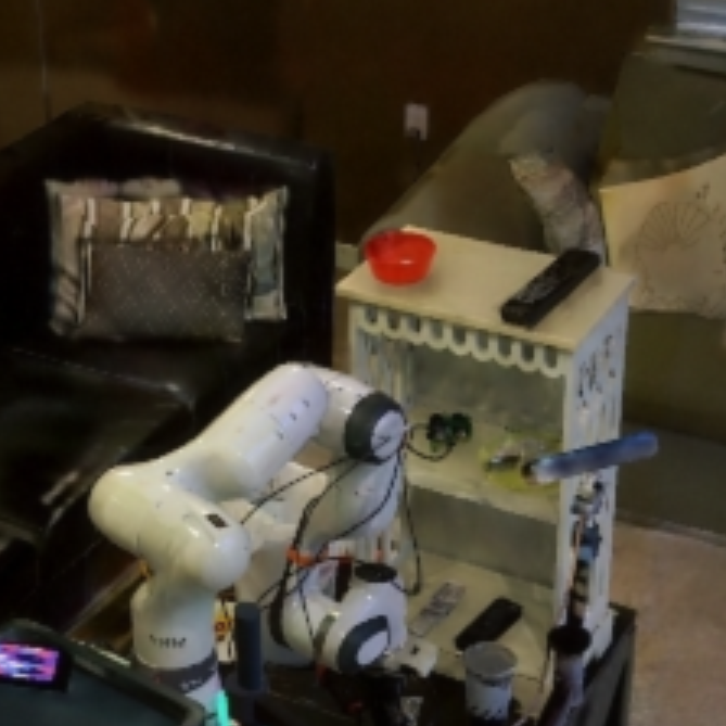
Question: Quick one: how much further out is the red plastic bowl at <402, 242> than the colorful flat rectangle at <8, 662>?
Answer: That's about 0.6 m.

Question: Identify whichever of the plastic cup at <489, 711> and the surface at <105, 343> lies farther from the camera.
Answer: That's the surface at <105, 343>.

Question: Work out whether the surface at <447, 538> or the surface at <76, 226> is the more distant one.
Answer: It would be the surface at <76, 226>.

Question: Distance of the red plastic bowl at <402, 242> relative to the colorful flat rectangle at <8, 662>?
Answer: approx 1.0 m

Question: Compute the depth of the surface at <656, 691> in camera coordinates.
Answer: Looks like 3.9 m.

